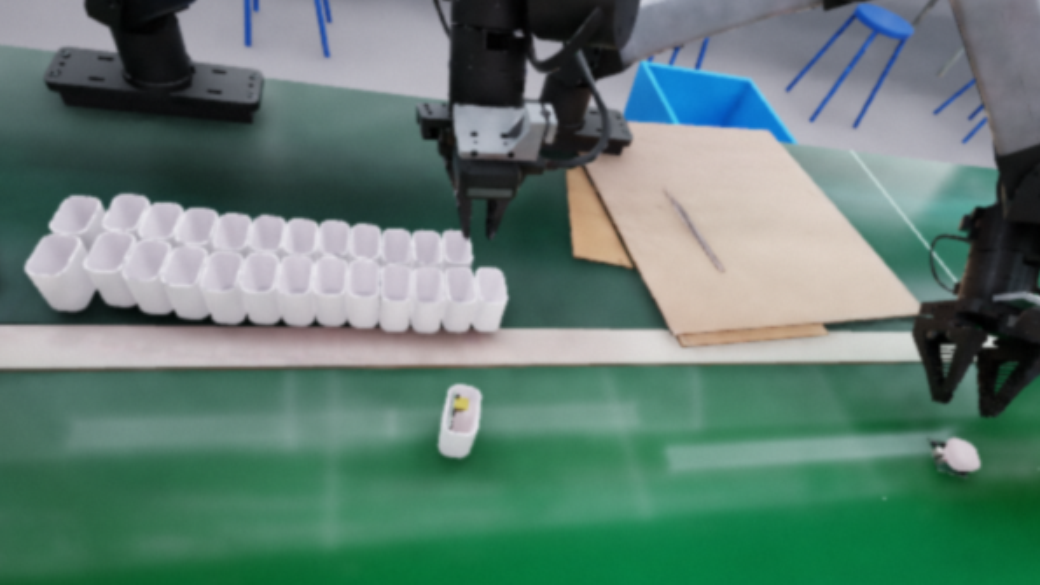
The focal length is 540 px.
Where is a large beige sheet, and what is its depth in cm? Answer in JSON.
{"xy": [719, 178], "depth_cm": 75.5}
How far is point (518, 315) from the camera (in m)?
0.538
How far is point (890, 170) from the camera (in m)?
0.906
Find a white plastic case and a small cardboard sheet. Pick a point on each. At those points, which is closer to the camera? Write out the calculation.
White plastic case: at (486, 309), depth ≈ 48.8 cm
Small cardboard sheet: at (582, 208), depth ≈ 65.3 cm
Depths: 48.8 < 65.3
Answer: white plastic case
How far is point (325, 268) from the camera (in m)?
0.478
